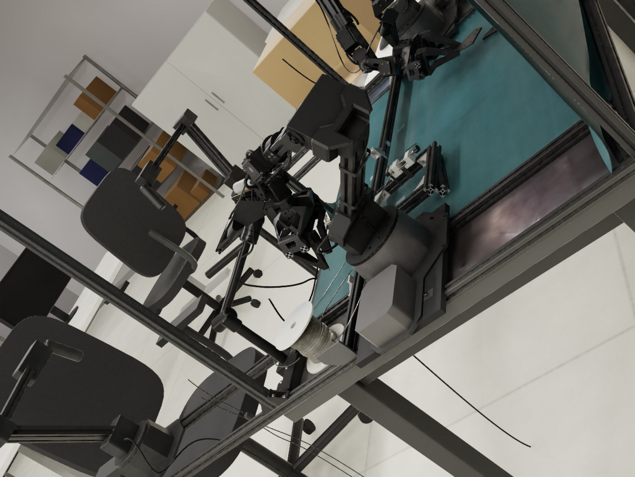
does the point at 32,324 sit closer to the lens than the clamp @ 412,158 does No
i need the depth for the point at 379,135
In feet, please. 6.2
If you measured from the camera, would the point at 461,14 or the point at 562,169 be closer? point at 562,169
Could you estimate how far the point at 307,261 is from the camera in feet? 4.3
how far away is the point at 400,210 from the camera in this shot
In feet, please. 4.0
